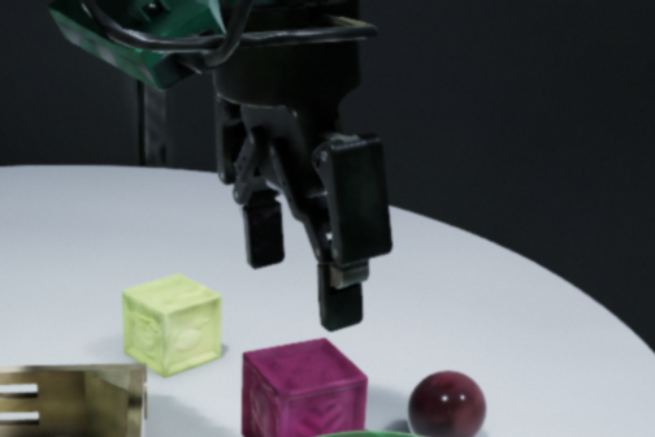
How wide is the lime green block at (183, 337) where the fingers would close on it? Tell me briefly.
Around 2.9 inches across.
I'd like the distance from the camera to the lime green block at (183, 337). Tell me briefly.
Roughly 32.5 inches from the viewpoint.
